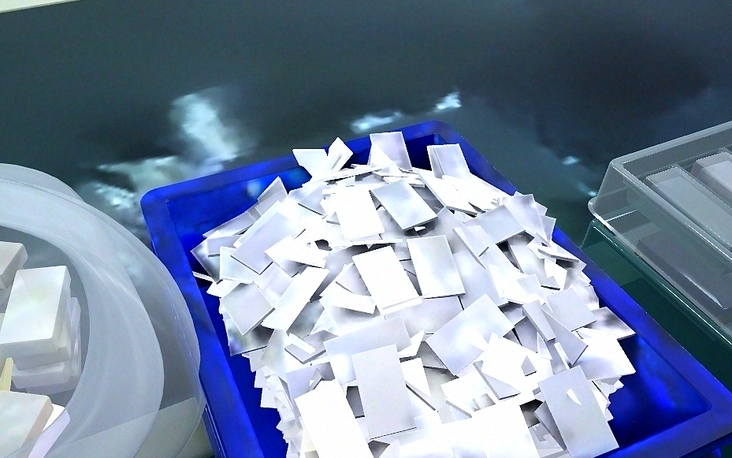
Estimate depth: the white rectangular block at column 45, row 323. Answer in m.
The depth is 0.408 m.
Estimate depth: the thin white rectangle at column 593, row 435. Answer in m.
The depth is 0.315 m.
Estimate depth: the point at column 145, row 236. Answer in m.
The depth is 0.549 m.
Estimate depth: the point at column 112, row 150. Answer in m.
The depth is 0.630 m.
